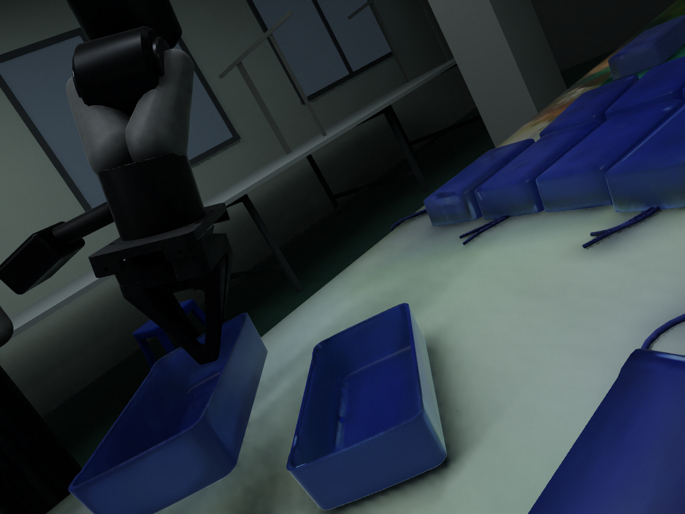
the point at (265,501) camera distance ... 32.3 cm.
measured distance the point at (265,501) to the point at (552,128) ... 51.3 cm.
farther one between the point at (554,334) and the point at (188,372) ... The point at (188,372).
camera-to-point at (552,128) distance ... 63.2 cm.
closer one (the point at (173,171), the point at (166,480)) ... The point at (166,480).
